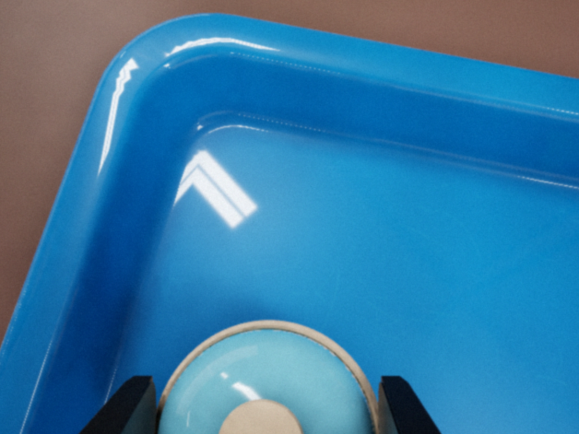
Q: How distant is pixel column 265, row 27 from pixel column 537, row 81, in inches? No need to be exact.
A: 4
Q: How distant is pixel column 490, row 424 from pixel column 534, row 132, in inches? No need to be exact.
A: 4
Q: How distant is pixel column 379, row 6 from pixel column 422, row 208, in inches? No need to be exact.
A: 4
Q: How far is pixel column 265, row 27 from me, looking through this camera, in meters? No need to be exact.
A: 0.20
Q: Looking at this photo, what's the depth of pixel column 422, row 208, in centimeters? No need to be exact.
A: 21
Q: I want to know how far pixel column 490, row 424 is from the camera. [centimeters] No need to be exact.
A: 19
